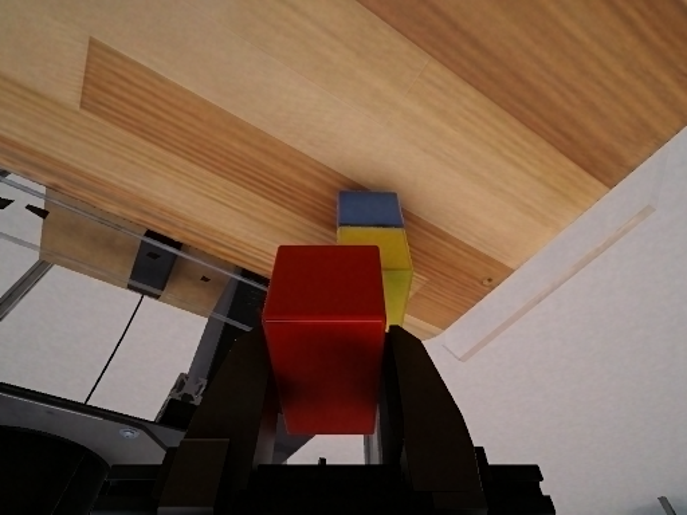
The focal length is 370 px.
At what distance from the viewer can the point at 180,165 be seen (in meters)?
0.169

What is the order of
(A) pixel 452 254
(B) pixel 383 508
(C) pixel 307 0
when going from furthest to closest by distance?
(A) pixel 452 254 > (C) pixel 307 0 > (B) pixel 383 508

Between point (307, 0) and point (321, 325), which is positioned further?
point (307, 0)

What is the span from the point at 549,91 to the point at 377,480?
0.154 m

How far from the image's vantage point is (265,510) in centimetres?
7.9

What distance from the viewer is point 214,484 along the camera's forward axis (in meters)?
0.075

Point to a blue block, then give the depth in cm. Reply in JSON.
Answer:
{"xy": [373, 208], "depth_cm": 16.3}

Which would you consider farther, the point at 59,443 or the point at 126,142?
the point at 59,443

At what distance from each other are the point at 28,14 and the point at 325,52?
10.7cm

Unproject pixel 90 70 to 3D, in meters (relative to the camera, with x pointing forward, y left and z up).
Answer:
(0.144, 0.099, 0.073)

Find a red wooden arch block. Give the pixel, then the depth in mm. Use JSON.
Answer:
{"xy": [310, 291], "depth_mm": 93}

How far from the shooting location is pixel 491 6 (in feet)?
0.427

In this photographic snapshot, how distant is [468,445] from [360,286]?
0.043 m

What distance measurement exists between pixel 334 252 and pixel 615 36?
0.134 m

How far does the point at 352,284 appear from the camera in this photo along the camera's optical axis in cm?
9.4

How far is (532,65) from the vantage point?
14.2cm

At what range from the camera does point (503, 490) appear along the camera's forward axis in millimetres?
85

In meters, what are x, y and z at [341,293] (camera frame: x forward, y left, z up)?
(0.092, 0.001, -0.009)

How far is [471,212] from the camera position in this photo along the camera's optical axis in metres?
0.185
